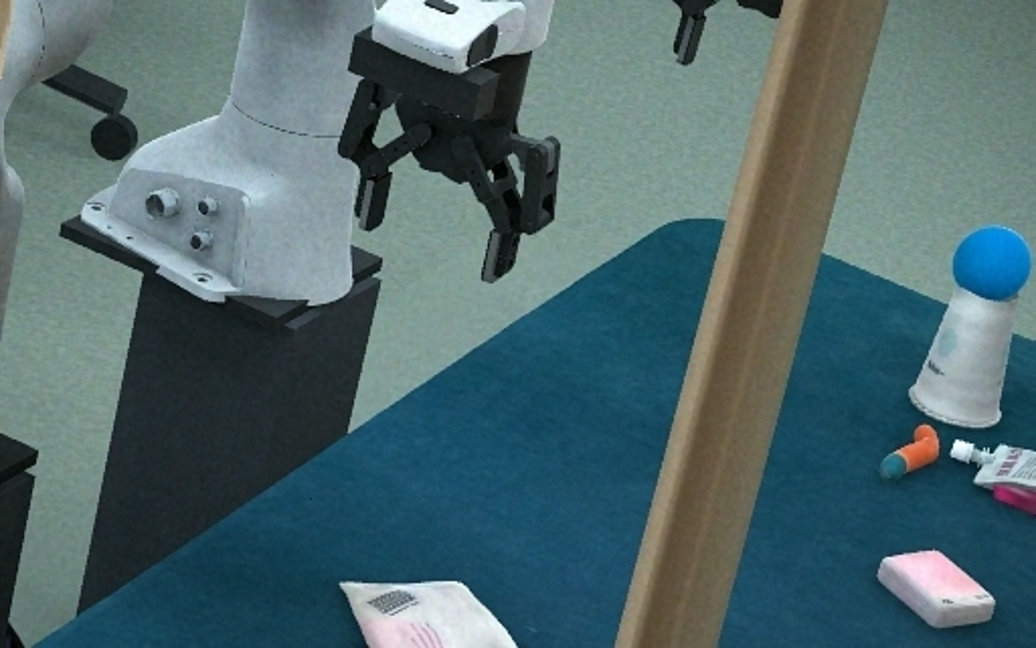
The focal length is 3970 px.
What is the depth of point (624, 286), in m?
3.30
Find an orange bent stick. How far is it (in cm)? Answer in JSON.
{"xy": [921, 450], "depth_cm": 310.1}
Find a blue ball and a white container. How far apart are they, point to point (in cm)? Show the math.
Blue ball: pixel (978, 264), depth ≈ 315.2 cm
White container: pixel (945, 387), depth ≈ 318.8 cm
Gap across the image ≈ 10.1 cm
Depth gap = 318.8 - 315.2 = 3.6 cm
Total distance = sqrt(gap across the image^2 + depth gap^2) = sqrt(10.1^2 + 3.6^2) = 10.7 cm
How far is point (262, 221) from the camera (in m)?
3.08
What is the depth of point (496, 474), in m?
2.94
